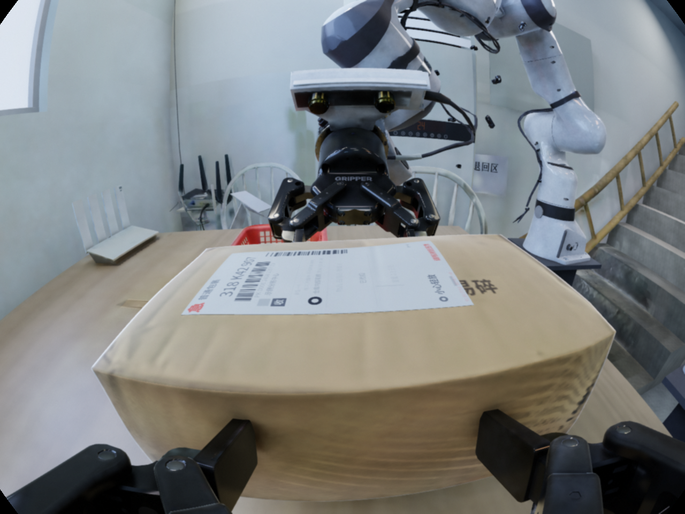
Input: Would you say the white chair at [452, 175] or the yellow-brown poles at [578, 205] is farther from the camera?
Output: The yellow-brown poles is the more distant one.
Input: Would you say the white router at [133, 236] or the spot at pixel [459, 287] is farther from the camera?
Output: The white router at [133, 236] is the more distant one.
Input: Would you say the brown cardboard parcel at [366, 362] or the spot at pixel [303, 301] is farther from the camera?
Output: The spot at pixel [303, 301] is the more distant one.
Input: Would you say the spot at pixel [296, 186] or the spot at pixel [421, 405] is farther from the camera?
Output: The spot at pixel [296, 186] is the more distant one.
Input: Would you say the spot at pixel [153, 62] or the spot at pixel [208, 434] is farther from the camera?
Output: The spot at pixel [153, 62] is the more distant one.
